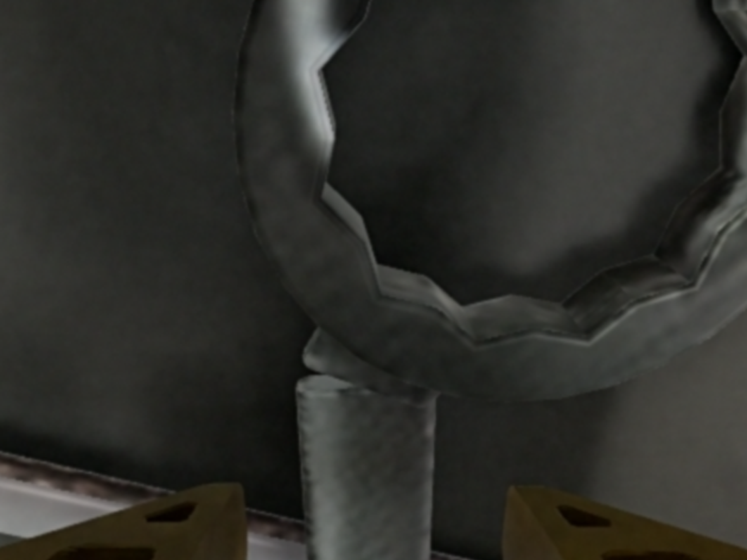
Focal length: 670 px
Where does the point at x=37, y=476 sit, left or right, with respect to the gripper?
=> Left, that's it.
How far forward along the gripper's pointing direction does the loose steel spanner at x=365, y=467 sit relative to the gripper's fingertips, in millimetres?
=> Around 8 mm to go.
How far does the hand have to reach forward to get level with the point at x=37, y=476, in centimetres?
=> Around 1.1 cm forward.
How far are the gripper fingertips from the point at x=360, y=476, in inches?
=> Distance is 0.3 in.
